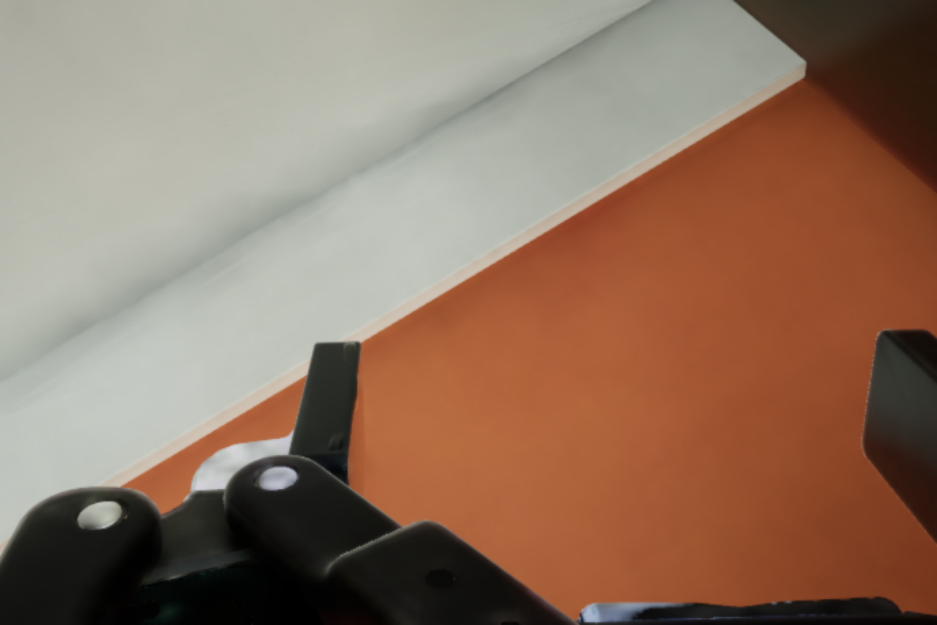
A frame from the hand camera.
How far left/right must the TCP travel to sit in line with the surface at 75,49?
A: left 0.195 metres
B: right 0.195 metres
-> A: left 0.195 metres
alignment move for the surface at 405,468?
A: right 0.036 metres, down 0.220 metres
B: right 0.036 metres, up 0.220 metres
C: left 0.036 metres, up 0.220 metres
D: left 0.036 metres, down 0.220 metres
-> D: left 0.036 metres, down 0.220 metres
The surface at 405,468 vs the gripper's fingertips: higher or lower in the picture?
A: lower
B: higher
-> A: lower
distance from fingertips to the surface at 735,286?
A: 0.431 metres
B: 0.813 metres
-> A: 0.431 metres
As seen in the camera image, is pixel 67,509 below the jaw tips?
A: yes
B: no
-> A: yes
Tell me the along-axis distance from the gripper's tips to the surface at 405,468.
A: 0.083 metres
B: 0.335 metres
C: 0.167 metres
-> B: 0.335 metres
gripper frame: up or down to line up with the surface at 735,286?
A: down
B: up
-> A: down
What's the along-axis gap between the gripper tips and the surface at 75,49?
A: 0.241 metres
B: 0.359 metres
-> B: 0.359 metres
